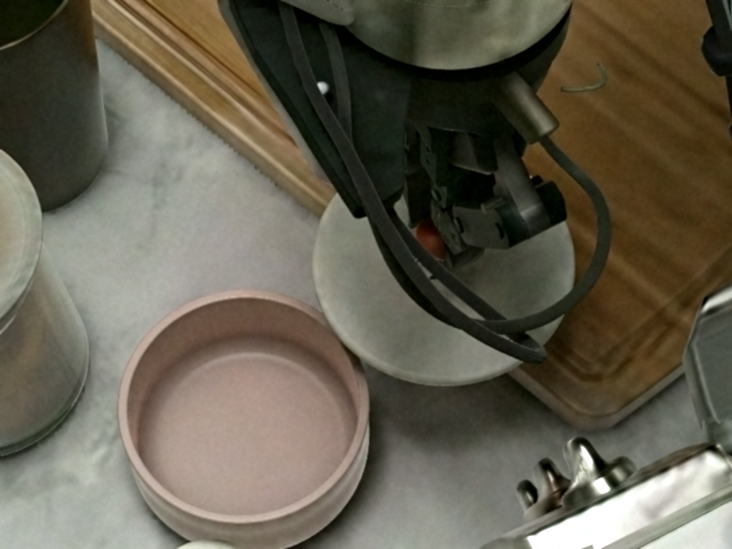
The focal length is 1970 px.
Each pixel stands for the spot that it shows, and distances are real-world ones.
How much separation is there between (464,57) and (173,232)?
1.169 feet

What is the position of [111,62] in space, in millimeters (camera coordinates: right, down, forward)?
(-128, -107, 992)

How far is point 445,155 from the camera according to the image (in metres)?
0.726

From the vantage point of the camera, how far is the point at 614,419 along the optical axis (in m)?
0.898

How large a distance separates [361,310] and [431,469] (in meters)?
0.101

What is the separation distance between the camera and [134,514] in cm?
89.0

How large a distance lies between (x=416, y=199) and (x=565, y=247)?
0.241 feet

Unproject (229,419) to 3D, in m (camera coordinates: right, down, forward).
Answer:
(-0.063, 0.067, 0.902)

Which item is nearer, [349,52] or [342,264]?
[349,52]

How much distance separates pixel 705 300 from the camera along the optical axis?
71.1cm

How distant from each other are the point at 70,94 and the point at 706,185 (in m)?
0.303

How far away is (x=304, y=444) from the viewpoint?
2.943ft

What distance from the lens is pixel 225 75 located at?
96.6 cm

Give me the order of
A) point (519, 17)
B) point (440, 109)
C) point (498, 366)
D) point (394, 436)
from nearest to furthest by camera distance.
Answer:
point (519, 17) < point (440, 109) < point (498, 366) < point (394, 436)

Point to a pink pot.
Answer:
(233,366)

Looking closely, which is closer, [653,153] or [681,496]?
[681,496]

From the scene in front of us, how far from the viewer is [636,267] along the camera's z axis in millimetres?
920

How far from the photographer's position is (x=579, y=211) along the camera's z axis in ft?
3.058
